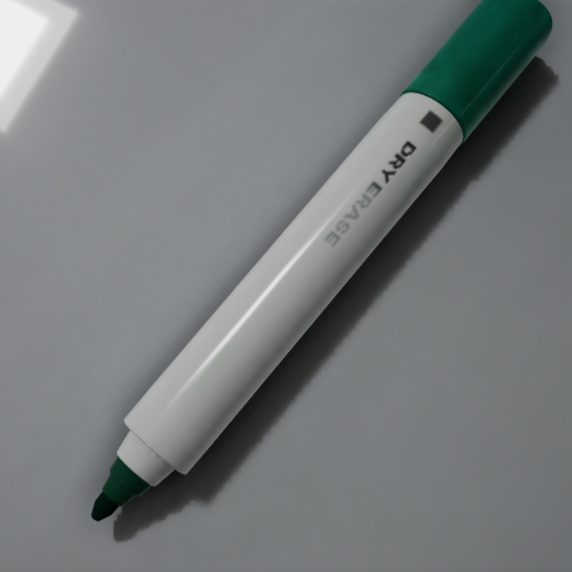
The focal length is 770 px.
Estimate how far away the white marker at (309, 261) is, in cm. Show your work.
True size ≈ 12.0 cm
Endpoints: (94, 519), (441, 105)
Apparent size = √((441 − 94)² + (519 − 105)²) = 540 px
Distance from the camera = focal length × true size ÷ apparent size = 770 × 12.0 ÷ 540 = 17.1 cm
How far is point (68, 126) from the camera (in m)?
0.196
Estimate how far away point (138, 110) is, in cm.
19.5
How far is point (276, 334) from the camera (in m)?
0.166
